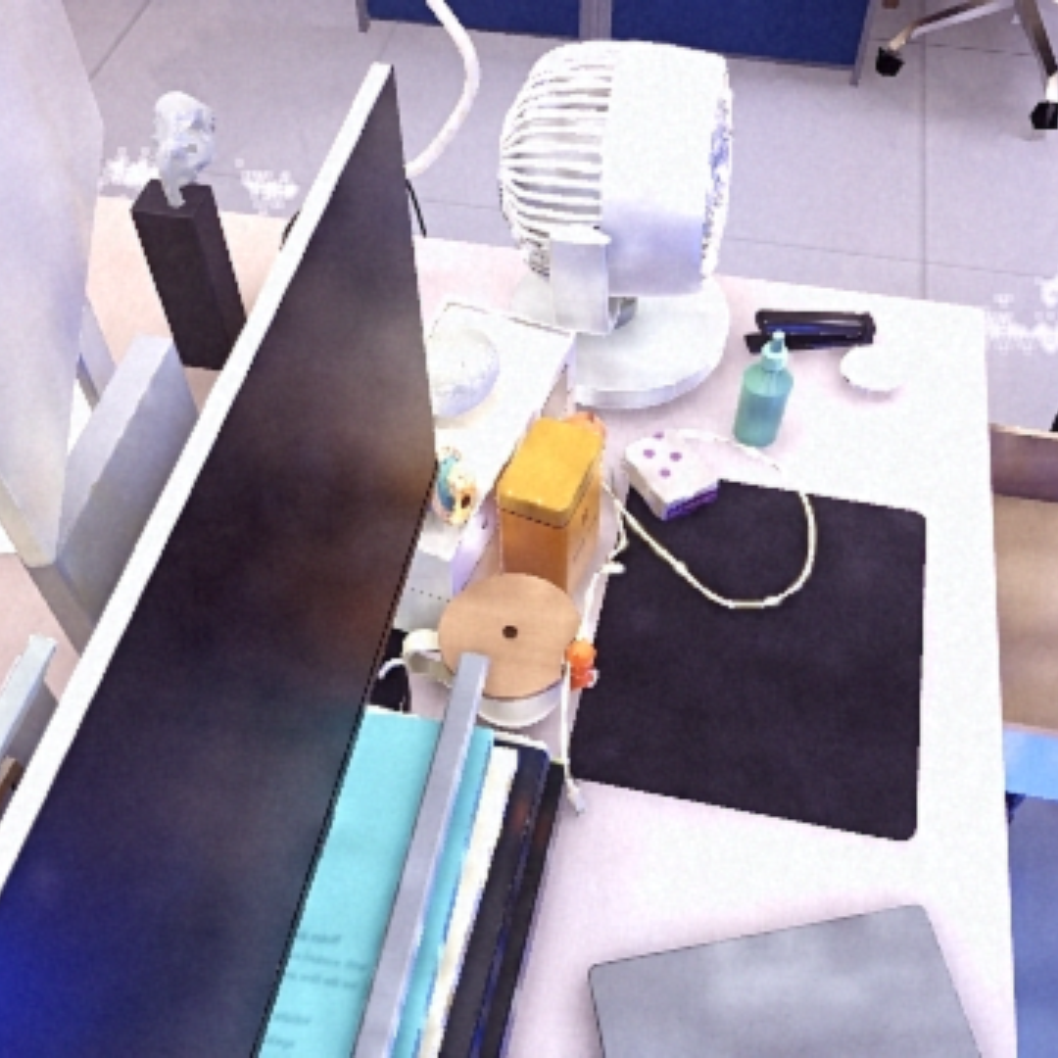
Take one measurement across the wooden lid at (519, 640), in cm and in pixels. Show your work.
Real size ≈ 9.3 cm
Endpoints: (441, 614), (563, 655)
Size in the image = √((563 − 441)² + (655 − 614)²) = 129 px
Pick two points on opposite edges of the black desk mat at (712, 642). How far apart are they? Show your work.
Real size ≈ 25.2 cm
Endpoints: (596, 623), (922, 678)
Size in the image = √((922 − 596)² + (678 − 623)²) = 331 px
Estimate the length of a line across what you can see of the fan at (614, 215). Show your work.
Real size ≈ 30.1 cm
Endpoints: (614, 41), (614, 408)
Size in the image = 408 − 41 = 367 px
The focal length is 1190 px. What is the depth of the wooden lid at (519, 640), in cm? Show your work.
Depth = focal length × real size / size in the image = 1190 × 9.3 / 129 = 85.8 cm
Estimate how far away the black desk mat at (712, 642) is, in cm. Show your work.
Depth = focal length × real size / size in the image = 1190 × 25.2 / 331 = 90.6 cm
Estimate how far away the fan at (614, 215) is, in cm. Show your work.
Depth = focal length × real size / size in the image = 1190 × 30.1 / 367 = 97.6 cm
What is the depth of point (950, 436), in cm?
105.8
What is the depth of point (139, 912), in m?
0.411
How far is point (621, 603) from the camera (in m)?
0.943
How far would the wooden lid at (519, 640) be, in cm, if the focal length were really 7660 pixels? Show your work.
Depth = focal length × real size / size in the image = 7660 × 9.3 / 129 = 552.2 cm
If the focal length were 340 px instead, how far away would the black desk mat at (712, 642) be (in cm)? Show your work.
Depth = focal length × real size / size in the image = 340 × 25.2 / 331 = 25.9 cm
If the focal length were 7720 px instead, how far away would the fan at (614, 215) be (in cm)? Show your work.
Depth = focal length × real size / size in the image = 7720 × 30.1 / 367 = 633.2 cm
